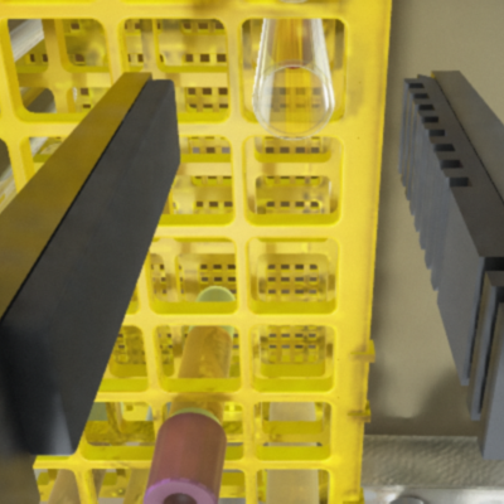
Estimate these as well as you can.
vertical error from the gripper axis to the spot at pixel column 357, row 488, wrist view (centimetres) = down: 10.1
the spot at pixel column 20, row 150 depth along approach from the jaw tips (centimetres) = 2.9
Own-frame vertical TCP shift toward the spot at pixel column 429, row 488 = down
the spot at pixel column 20, row 150 sideways correction (centimetres) = left: 4.8
the tube at pixel column 292, row 72 distance (gripper tips) (centimetres) = 4.8
required lateral move for the spot at pixel column 429, row 488 = right
gripper advance to level with the spot at pixel column 357, row 488 (centimetres) = 3.0
sideways move to the spot at pixel column 357, row 488 (centimetres) = right: 1.5
